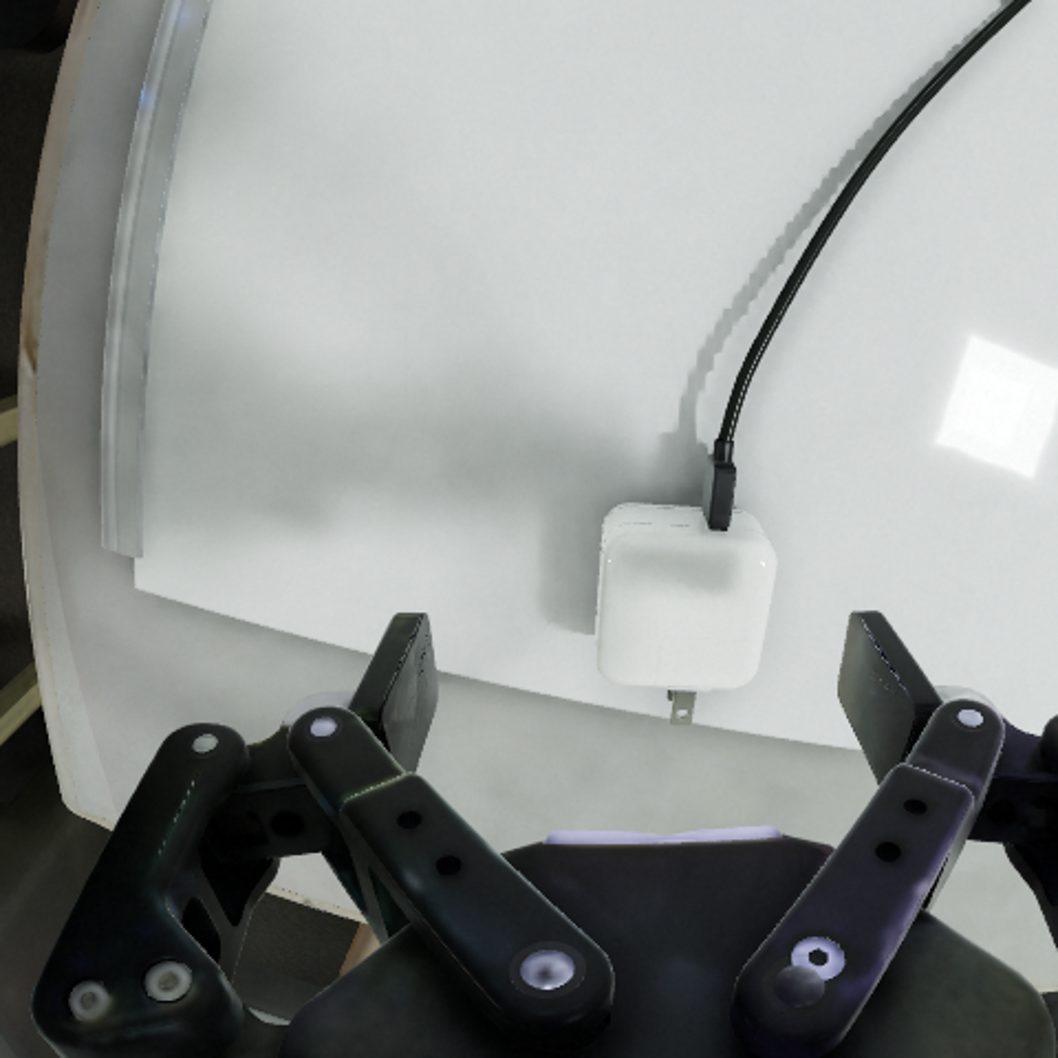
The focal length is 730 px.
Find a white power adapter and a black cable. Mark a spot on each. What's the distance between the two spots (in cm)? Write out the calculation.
White power adapter: pixel (677, 609), depth ≈ 18.3 cm
Black cable: pixel (876, 153), depth ≈ 15.9 cm
Difference across the image ≈ 12.7 cm
Depth difference = 18.3 - 15.9 = 2.4 cm
Total distance = sqrt(difference across the image^2 + depth difference^2) = sqrt(12.7^2 + 2.4^2) = 12.9 cm
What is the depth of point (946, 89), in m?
0.157
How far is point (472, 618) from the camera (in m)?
0.215
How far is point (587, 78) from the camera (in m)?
0.160
